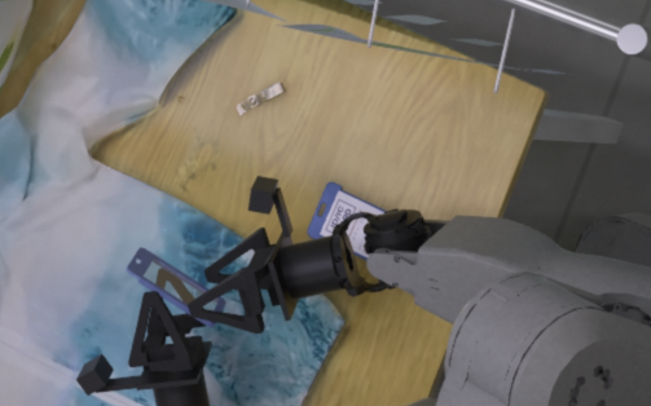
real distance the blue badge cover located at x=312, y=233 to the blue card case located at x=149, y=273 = 0.2 meters
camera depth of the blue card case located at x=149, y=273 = 2.0 meters
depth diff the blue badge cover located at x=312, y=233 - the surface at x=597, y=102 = -0.6 meters
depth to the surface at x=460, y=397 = 1.4 meters
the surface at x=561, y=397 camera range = 1.4 meters
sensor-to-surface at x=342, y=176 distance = 2.1 meters
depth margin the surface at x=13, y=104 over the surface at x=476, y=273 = 0.4 meters
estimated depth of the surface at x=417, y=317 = 2.1 meters
